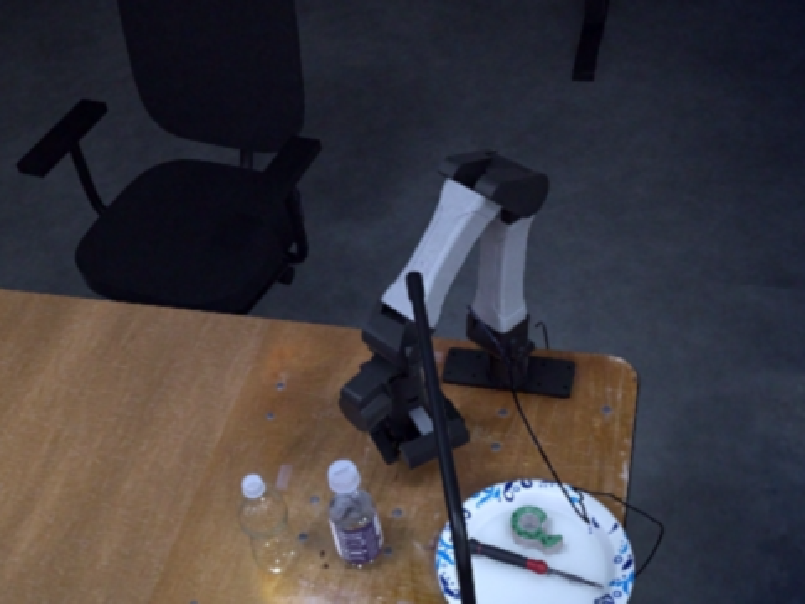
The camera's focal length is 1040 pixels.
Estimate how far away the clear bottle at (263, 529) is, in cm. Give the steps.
Actual size ≈ 5.6 cm
Edge pixels: (248, 535), (288, 520)
Size in the image = sqrt((288 - 248)^2 + (535 - 520)^2) = 43 px
Depth = focal length * actual size / size in the image = 1040 * 5.6 / 43 = 135.4 cm
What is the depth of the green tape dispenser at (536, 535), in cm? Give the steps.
Actual size ≈ 7.6 cm
Edge pixels: (516, 509), (551, 555)
Size in the image = sqrt((551 - 516)^2 + (555 - 509)^2) = 58 px
Depth = focal length * actual size / size in the image = 1040 * 7.6 / 58 = 136.3 cm
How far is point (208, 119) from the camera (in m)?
2.457
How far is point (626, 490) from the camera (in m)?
1.450
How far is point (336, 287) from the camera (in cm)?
289.6
